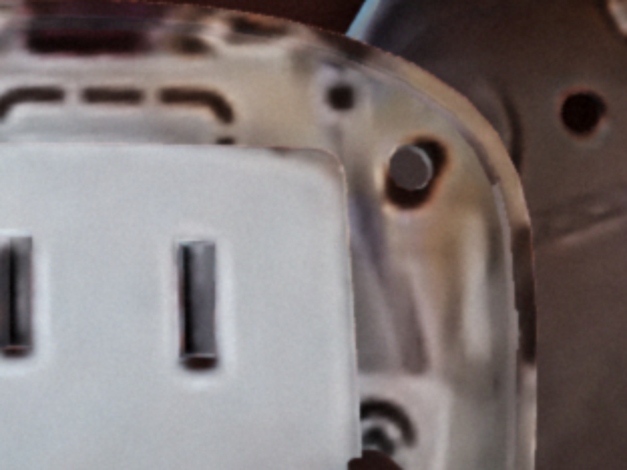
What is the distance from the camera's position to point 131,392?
0.316 ft

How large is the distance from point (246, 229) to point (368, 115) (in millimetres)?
23

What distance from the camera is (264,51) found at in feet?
0.39

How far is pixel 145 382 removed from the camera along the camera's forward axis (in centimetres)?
9.7

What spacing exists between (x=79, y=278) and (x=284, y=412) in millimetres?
18

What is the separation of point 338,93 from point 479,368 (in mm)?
26

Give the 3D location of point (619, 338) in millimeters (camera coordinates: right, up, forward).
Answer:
(44, -15, 201)

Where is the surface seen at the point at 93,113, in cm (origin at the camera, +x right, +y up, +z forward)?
(-1.9, 1.0, 11.9)

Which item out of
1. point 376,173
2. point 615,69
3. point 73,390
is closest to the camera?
point 73,390

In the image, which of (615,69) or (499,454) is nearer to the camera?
(499,454)

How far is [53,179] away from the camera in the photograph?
10.1 centimetres

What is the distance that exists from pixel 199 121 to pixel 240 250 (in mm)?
22

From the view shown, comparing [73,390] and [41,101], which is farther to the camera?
[41,101]

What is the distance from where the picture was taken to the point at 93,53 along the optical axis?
0.12 meters

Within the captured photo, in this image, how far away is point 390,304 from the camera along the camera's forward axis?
11.6 centimetres

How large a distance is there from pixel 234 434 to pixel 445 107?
1.38 inches

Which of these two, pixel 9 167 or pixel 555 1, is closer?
pixel 9 167

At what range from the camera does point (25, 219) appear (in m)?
0.10

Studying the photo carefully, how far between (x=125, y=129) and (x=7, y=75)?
0.01 meters

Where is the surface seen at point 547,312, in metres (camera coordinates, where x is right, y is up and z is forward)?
(0.033, -0.011, 0.199)

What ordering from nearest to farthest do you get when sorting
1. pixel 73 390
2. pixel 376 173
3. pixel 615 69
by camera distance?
pixel 73 390, pixel 376 173, pixel 615 69

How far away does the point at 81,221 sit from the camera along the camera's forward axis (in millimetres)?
100

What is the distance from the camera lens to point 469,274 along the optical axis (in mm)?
117
